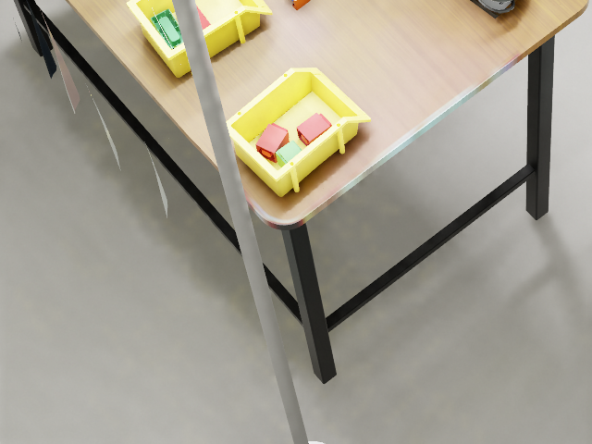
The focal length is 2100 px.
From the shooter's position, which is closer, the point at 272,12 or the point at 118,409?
the point at 272,12

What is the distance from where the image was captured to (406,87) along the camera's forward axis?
300.7cm

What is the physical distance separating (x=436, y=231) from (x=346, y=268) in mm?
173

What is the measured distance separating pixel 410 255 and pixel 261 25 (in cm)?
59.7

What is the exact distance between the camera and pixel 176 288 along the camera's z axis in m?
3.721

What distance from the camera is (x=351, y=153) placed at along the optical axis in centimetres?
297.0

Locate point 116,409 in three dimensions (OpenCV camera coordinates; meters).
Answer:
(-0.311, 0.324, 3.632)

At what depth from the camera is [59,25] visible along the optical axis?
397.9 cm

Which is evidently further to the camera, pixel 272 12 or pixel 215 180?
pixel 215 180

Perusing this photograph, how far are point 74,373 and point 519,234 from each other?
0.818 m

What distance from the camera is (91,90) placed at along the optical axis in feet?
12.834

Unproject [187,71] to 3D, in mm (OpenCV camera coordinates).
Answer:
(-158, -218, 3048)

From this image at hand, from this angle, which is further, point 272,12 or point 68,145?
point 68,145

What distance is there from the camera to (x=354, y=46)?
9.987 feet

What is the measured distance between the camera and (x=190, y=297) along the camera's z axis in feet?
12.173

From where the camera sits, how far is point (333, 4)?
10.100ft

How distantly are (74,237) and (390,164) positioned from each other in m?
0.585
